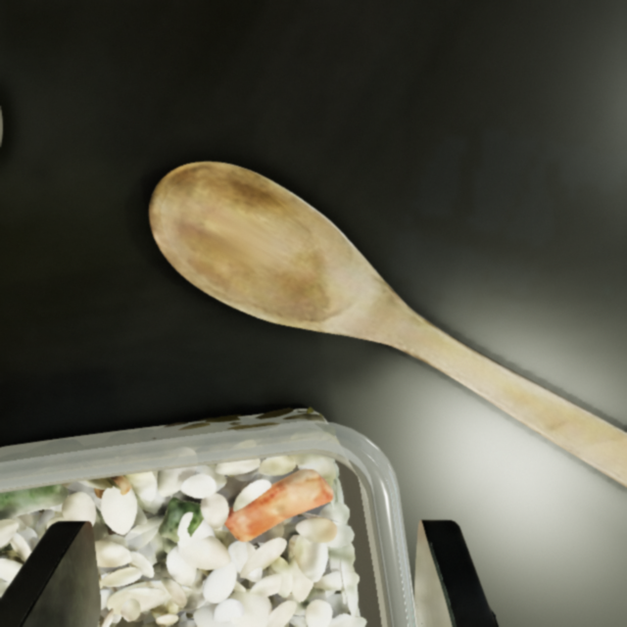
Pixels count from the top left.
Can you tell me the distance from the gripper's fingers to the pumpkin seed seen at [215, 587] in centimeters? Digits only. 11.4
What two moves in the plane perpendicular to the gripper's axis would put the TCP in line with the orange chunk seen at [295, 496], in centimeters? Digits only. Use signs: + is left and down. [-0.4, +3.7]
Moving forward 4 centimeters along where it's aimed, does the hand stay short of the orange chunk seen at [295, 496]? Yes.
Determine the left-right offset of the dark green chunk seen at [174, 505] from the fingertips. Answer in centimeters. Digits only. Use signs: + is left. +3.8
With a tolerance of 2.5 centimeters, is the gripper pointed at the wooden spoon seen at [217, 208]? No.
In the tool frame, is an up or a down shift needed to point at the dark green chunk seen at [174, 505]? down
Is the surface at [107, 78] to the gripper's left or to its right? left
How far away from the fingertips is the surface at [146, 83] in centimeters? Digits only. 15.6
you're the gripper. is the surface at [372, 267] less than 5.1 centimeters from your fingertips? No.
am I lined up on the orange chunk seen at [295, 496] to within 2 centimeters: No.
